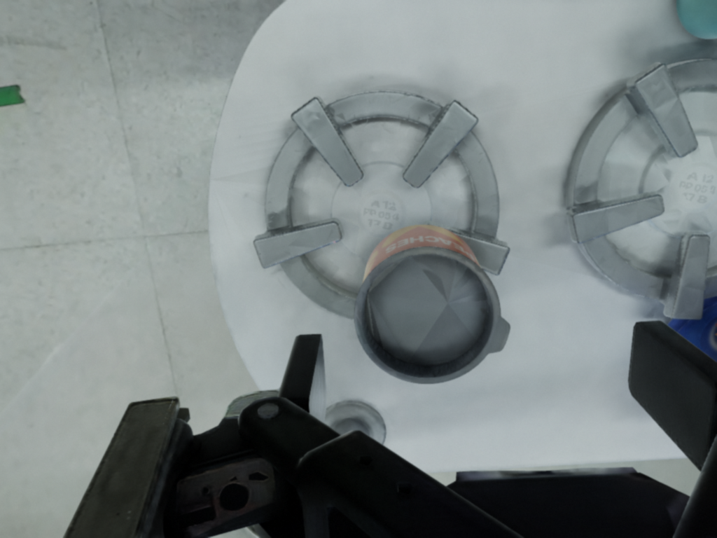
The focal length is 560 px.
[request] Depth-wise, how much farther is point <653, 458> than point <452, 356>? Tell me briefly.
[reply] It's 0.094 m deeper.
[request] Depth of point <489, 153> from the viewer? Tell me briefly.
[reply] 0.313 m.
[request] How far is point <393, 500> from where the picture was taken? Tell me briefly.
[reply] Depth: 0.079 m.
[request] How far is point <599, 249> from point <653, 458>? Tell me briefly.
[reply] Close to 0.152 m.
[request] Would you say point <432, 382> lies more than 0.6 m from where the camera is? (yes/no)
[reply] No.
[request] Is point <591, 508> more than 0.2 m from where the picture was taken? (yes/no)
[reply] No.
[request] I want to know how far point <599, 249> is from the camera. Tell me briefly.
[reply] Roughly 0.315 m from the viewpoint.
